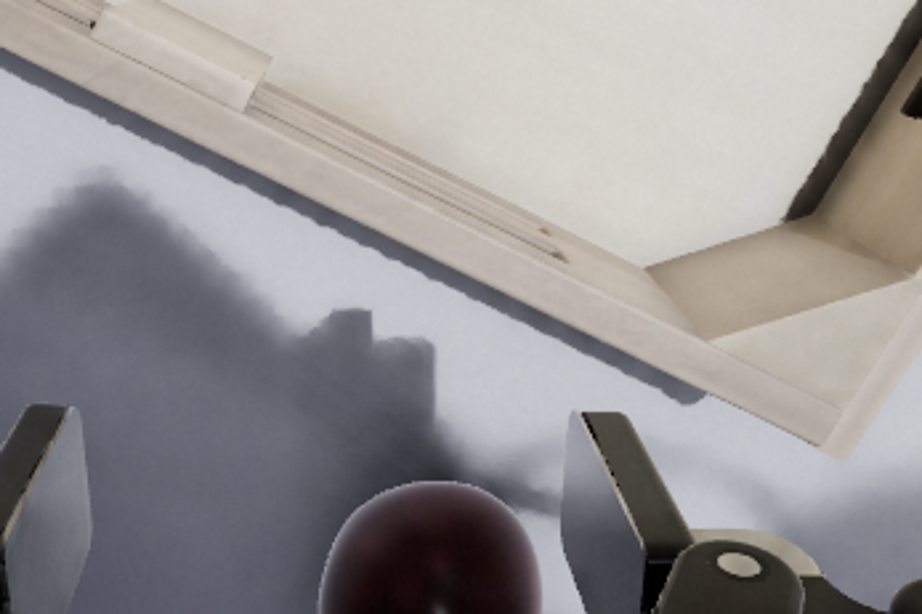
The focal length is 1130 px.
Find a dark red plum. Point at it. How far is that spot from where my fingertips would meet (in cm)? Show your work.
Where the fingertips would meet: at (325, 449), depth: about 16.2 cm
Dark red plum: at (442, 594), depth: about 23.0 cm
Forward = object depth - fingertip depth = 23.0 - 16.2 = 6.8 cm
Right of the fingertips: about 2.4 cm
Down from the fingertips: about 4.6 cm
Straight-line distance = sqrt(forward^2 + right^2 + down^2) = sqrt(6.8^2 + 2.4^2 + 4.6^2) = 8.6 cm
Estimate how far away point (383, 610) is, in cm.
23.1
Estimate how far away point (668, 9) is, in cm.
24.3
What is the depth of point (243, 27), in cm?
24.6
